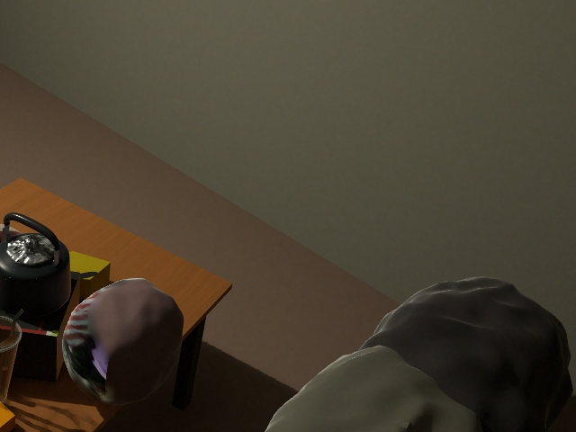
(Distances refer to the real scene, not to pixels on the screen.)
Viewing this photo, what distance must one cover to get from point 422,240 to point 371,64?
0.650 metres

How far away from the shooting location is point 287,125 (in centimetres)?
263.8

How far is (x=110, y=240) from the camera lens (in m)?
1.877

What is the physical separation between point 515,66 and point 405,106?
392mm

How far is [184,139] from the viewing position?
298.9 centimetres

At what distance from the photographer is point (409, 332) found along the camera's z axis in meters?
1.635

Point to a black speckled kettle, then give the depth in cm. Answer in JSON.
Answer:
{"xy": [28, 283], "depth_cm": 136.4}

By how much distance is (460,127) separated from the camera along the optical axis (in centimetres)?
223.4

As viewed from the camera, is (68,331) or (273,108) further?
(273,108)

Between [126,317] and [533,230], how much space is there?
142.1 cm

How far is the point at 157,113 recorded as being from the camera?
3025 millimetres

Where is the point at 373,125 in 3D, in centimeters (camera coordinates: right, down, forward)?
(29.6, -31.5, 242.0)

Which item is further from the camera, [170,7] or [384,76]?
[170,7]

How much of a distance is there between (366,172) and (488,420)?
47.43 inches

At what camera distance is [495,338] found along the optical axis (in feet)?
5.314

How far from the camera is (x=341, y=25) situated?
2339 millimetres

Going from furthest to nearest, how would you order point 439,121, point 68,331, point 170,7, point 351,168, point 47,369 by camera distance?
point 170,7, point 351,168, point 439,121, point 47,369, point 68,331

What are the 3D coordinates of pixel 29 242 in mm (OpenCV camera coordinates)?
(-515, 53, 1381)
